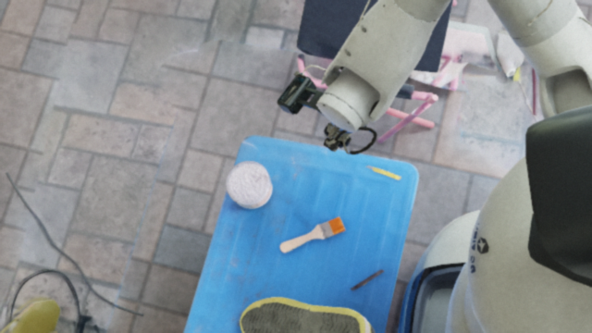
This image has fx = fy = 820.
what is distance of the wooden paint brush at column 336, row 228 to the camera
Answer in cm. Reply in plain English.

The scene depth at the wooden paint brush at column 336, row 228 is 169 cm.

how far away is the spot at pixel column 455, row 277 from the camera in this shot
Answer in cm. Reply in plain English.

Measured from the camera, the spot at pixel column 455, row 277 is 187 cm away.

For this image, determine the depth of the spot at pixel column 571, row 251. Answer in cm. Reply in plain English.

The depth of the spot at pixel column 571, row 251 is 74 cm.

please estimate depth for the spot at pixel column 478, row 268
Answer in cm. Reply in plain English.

The distance between the camera and the spot at pixel column 478, row 268 comes out to 107 cm.

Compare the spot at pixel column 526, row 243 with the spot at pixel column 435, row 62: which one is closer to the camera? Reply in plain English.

Between the spot at pixel column 435, row 62 and the spot at pixel column 526, row 243, the nearer to the camera turns out to be the spot at pixel column 526, row 243.

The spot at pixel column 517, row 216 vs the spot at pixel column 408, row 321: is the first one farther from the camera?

no

